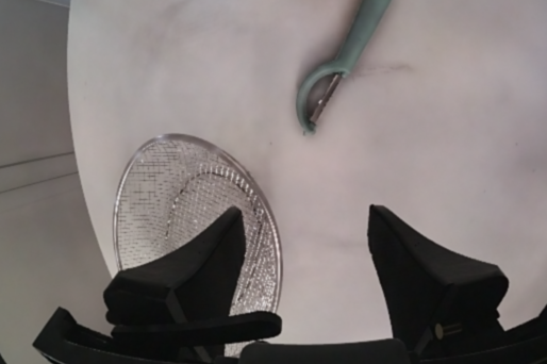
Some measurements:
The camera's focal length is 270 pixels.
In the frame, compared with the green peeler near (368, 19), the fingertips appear lower.
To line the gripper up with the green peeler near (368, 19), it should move 0.056 m to the right and 0.111 m up.
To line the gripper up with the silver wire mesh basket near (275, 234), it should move 0.024 m to the left and 0.059 m down.
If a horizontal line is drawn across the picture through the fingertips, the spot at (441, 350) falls below it.
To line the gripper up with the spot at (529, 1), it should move 0.237 m to the right and 0.160 m up.
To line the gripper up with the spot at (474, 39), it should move 0.162 m to the right and 0.104 m up.
